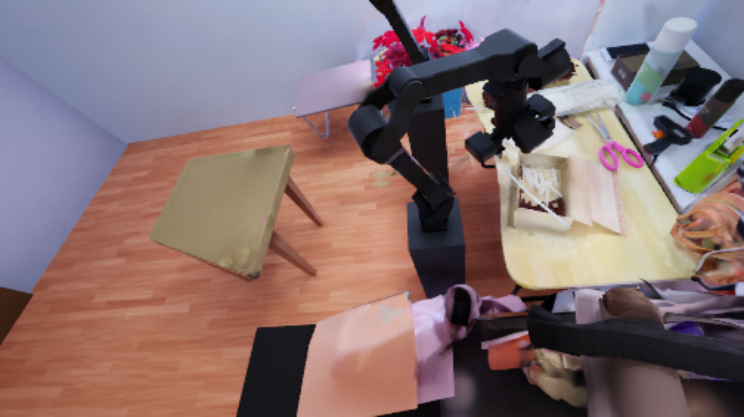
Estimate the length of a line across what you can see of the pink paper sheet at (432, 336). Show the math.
Actual span ≈ 18.2 cm
Edges: (430, 299), (436, 398)
Span in pixels = sqrt((436 - 430)^2 + (398 - 299)^2) = 99 px
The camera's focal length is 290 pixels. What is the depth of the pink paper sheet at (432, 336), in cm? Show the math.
Depth = focal length * actual span / span in pixels = 290 * 18.2 / 99 = 53.3 cm
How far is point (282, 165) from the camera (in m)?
0.984
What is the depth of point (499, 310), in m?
0.456
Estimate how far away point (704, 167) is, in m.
0.603
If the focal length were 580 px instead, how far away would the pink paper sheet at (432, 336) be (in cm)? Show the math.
Depth = focal length * actual span / span in pixels = 580 * 18.2 / 99 = 106.6 cm
